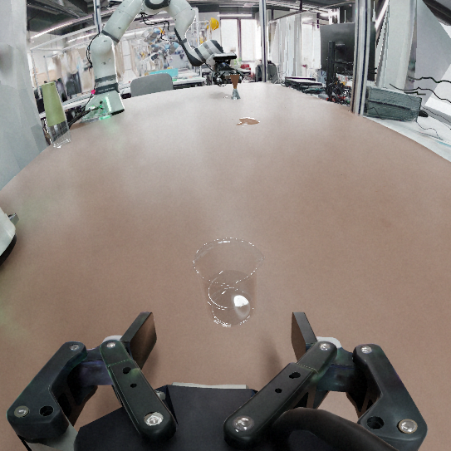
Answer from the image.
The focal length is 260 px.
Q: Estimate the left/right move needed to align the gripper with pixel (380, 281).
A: Right 15.0 cm
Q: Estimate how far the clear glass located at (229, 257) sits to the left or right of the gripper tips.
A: Right 0.1 cm
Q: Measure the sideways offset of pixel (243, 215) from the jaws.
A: Right 1.3 cm
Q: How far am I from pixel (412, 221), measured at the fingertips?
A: Approx. 30.1 cm
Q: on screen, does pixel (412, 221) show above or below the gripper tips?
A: Above
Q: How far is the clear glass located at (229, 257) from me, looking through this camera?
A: Approx. 20.8 cm
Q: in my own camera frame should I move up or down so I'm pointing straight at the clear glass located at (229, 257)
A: Up
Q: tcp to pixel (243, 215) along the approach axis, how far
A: Approx. 17.7 cm
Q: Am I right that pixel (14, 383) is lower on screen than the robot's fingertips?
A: Yes
